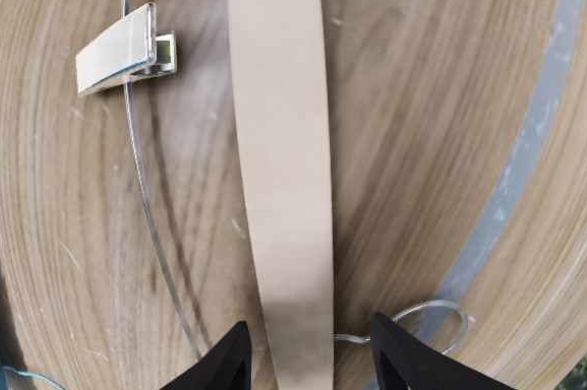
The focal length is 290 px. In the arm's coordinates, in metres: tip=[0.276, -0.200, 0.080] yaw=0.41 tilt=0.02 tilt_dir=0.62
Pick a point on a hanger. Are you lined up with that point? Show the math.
Hanger: at (277, 19)
Spot straight below the gripper: (309, 320)
Gap right in the picture ≈ -0.003 m
Gap up in the picture ≈ 0.105 m
Picture right, in the arm's axes = (cos(yaw), sin(yaw)) = (cos(0.41), sin(0.41)) = (0.917, 0.399)
Picture up, in the arm's axes = (-sin(yaw), cos(yaw)) = (-0.399, 0.917)
Move = gap right × picture right + gap up × picture up = -0.003 × (0.917, 0.399) + 0.105 × (-0.399, 0.917) = (-0.045, 0.095) m
Goal = tip + move = (0.276, -0.200) + (-0.045, 0.095) = (0.231, -0.105) m
Length of the move = √((-0.045)² + 0.095²) = 0.105 m
Lined up (within 0.02 m)? 0.105 ≥ 0.02, so no
